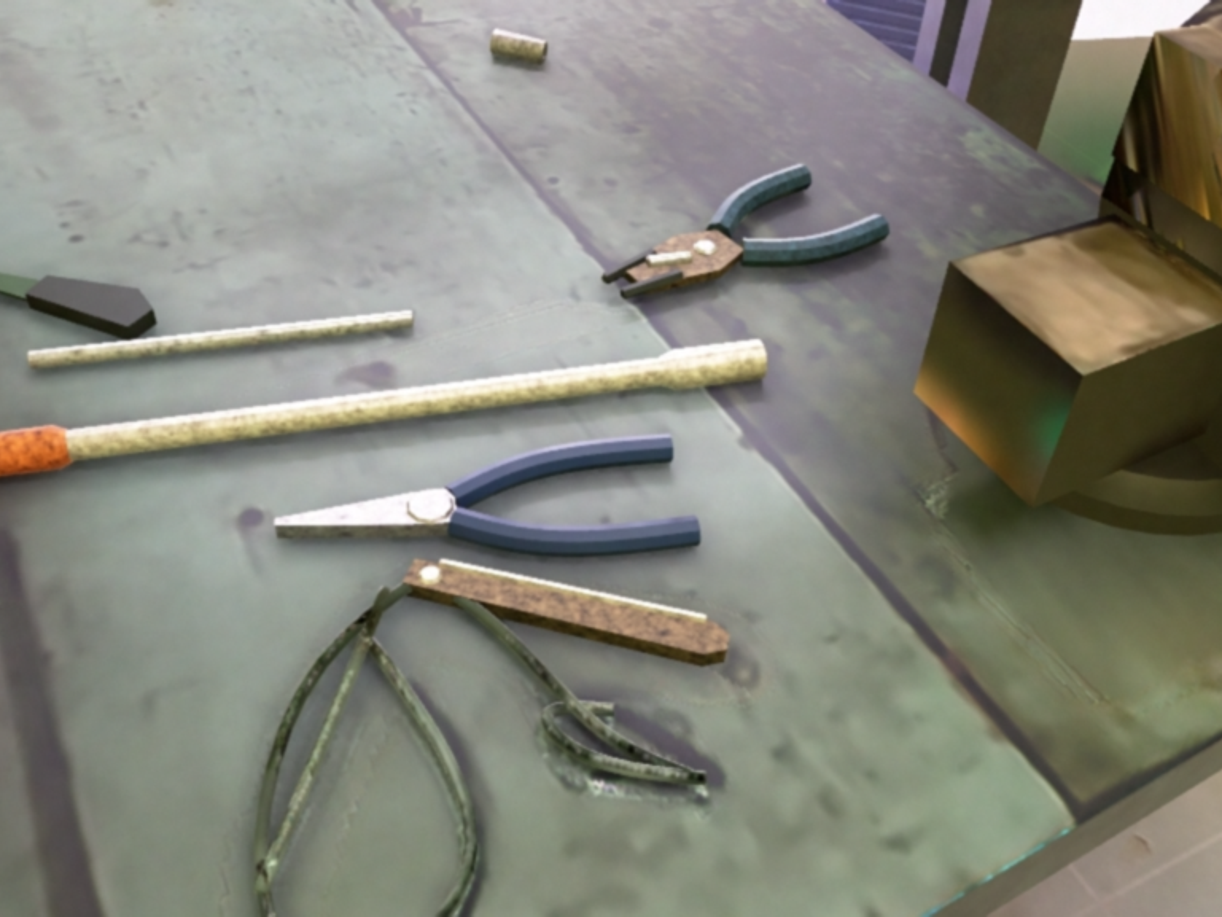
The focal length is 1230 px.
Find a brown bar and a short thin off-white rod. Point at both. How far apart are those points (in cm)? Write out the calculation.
Brown bar: at (648, 634), depth: about 36.7 cm
Short thin off-white rod: at (158, 347), depth: about 44.9 cm
Gap across the image: about 20.3 cm
Depth gap = 44.9 - 36.7 = 8.2 cm
Total distance = sqrt(gap across the image^2 + depth gap^2) = sqrt(20.3^2 + 8.2^2) = 21.9 cm
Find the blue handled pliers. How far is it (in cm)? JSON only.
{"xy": [427, 515], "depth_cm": 39.2}
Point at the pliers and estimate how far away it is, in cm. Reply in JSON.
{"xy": [681, 250], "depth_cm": 51.6}
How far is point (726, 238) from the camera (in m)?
0.525
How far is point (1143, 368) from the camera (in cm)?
36.8
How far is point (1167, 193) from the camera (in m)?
0.399
